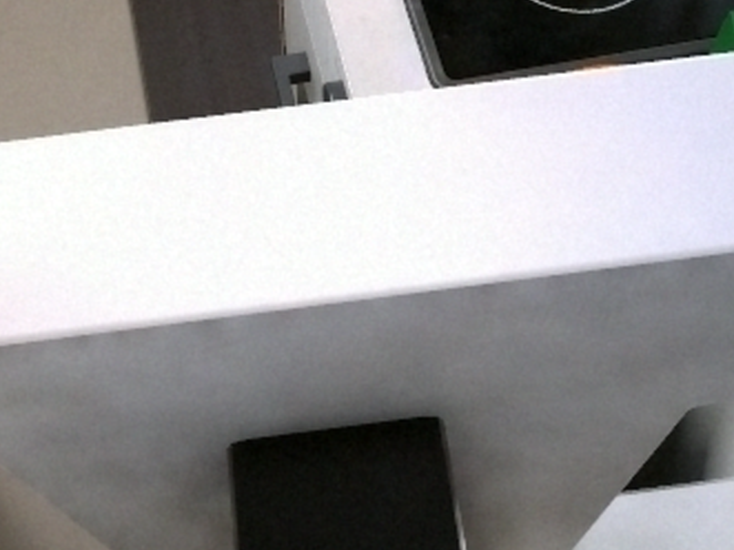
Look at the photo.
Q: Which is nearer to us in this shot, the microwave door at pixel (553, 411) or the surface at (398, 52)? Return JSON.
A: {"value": "microwave door at pixel (553, 411)"}
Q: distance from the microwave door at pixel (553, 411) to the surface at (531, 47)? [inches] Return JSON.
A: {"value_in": 19.2}
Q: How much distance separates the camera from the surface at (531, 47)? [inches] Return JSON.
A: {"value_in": 20.8}
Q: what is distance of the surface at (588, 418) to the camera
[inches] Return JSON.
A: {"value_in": 2.5}
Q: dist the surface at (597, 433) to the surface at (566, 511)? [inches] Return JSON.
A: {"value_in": 1.0}
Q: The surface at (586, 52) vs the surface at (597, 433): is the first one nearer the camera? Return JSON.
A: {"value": false}
